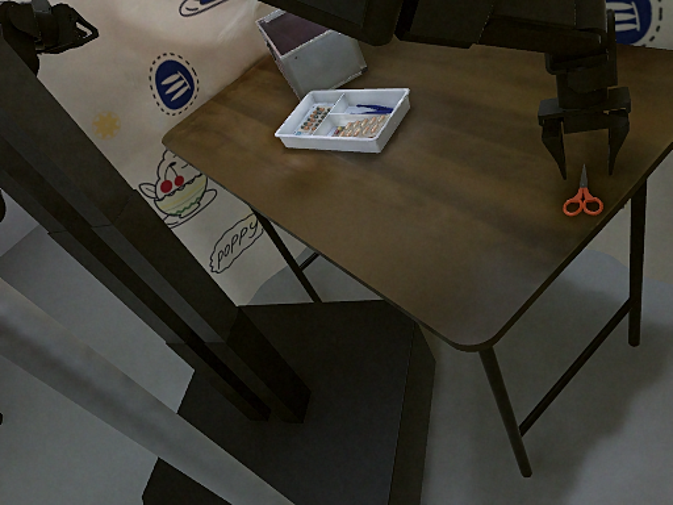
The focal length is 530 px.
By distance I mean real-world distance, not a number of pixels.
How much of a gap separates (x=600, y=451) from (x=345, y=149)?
0.869 m

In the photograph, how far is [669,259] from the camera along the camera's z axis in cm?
116.0

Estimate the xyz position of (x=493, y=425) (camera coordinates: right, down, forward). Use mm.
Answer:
(383, 422, 1294)

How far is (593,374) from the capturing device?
128.6 centimetres

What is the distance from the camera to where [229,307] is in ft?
3.280

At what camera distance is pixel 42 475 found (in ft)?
5.659

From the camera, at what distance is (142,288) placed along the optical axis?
36.65 inches

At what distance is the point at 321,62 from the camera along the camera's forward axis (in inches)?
42.86

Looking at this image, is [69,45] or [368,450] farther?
[368,450]

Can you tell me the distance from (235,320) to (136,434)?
80.1 centimetres

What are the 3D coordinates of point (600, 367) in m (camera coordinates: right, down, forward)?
(0.641, 0.280, 1.291)

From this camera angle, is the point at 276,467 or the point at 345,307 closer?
the point at 276,467

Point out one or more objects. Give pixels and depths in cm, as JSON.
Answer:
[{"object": "white plastic tray", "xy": [317, 140], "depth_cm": 98.4}, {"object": "orange scissors", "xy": [586, 195], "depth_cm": 69.3}]

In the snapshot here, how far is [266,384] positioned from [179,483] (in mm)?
374

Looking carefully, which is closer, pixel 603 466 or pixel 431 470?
pixel 603 466

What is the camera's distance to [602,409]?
1226 millimetres

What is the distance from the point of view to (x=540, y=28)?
52.6 cm

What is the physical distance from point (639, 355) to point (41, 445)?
6.123 feet
